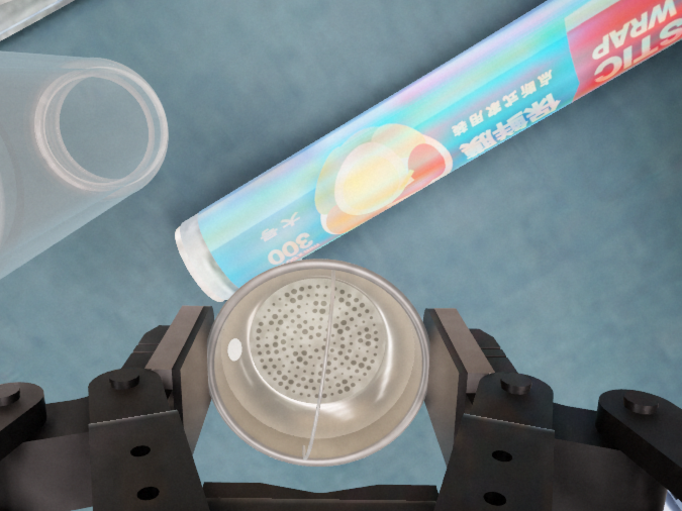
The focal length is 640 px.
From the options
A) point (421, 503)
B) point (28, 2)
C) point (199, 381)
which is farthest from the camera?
point (28, 2)

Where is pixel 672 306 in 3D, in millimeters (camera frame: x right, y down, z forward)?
(183, 28, 366)

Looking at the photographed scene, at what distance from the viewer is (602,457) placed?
103mm

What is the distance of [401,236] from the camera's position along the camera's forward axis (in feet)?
1.147

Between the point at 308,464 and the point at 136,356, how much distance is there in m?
0.050

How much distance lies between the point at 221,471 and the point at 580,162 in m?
0.269

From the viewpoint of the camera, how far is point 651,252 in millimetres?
357

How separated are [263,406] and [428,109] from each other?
0.175 metres

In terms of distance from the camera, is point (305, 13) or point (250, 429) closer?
point (250, 429)

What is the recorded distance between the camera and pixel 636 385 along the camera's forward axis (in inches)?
14.91

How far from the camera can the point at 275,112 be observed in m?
0.329

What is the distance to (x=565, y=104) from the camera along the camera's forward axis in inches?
11.84

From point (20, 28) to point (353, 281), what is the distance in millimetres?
250

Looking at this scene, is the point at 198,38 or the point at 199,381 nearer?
the point at 199,381

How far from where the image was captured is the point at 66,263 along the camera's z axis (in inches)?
13.63

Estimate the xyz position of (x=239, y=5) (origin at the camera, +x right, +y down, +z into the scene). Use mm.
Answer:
(-50, -122, 315)

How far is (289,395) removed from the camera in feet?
0.534
